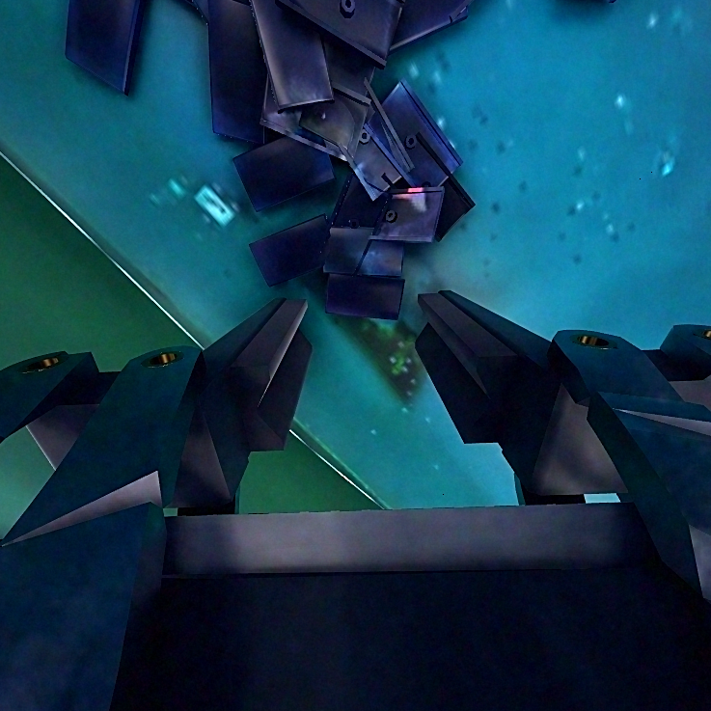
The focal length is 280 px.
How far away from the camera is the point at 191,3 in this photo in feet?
0.229

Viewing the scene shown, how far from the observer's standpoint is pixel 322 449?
0.447ft

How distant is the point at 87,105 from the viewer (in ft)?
0.262

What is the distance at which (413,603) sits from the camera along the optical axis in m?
0.019

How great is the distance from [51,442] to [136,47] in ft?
0.334

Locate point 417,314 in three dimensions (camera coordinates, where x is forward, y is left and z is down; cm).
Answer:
(10.9, -2.4, -1.6)

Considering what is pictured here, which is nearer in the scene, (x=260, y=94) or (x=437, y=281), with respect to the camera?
(x=260, y=94)

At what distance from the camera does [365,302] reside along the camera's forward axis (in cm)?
10.3

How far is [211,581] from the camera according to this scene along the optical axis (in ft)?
0.067

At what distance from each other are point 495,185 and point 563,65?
0.106 feet

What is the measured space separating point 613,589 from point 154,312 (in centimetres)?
13.3

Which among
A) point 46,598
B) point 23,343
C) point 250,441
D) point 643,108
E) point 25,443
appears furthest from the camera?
point 25,443

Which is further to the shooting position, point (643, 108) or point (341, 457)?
point (341, 457)

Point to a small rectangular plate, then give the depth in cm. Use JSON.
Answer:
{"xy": [380, 293], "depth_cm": 10.2}

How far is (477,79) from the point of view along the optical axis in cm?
8.1

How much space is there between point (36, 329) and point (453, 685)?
16.2 cm

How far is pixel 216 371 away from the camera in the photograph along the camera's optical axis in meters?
0.050

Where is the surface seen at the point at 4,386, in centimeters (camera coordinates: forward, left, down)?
(3.9, 5.0, 0.4)
